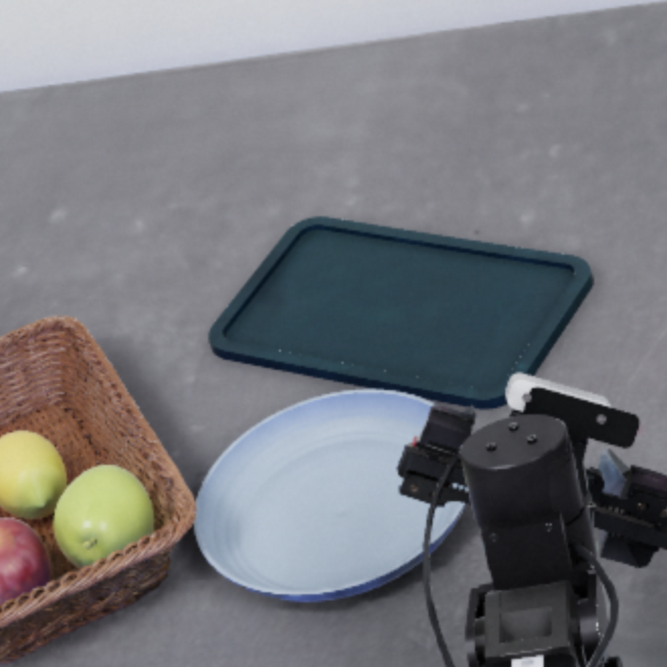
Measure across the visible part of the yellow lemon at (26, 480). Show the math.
Real span ≈ 6.4 cm
Edge pixels: (26, 430), (26, 518)
Span in the image = 518 − 430 = 88 px
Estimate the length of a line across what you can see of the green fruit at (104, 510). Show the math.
Real span ≈ 6.9 cm
Edge pixels: (54, 536), (145, 489)
Span in the image = √((145 − 54)² + (536 − 489)²) = 102 px
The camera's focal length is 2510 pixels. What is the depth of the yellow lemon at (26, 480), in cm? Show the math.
Distance from the camera = focal length × real span ÷ span in the image = 2510 × 6.4 ÷ 88 = 182.5 cm
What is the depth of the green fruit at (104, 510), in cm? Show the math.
Distance from the camera = focal length × real span ÷ span in the image = 2510 × 6.9 ÷ 102 = 169.8 cm
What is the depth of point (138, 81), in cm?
222.6
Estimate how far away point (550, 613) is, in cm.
132.7
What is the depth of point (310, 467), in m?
1.78
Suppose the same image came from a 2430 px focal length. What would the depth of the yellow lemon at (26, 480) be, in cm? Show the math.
Distance from the camera = focal length × real span ÷ span in the image = 2430 × 6.4 ÷ 88 = 176.7 cm
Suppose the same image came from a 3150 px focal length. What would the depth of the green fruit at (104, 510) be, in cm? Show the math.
Distance from the camera = focal length × real span ÷ span in the image = 3150 × 6.9 ÷ 102 = 213.1 cm
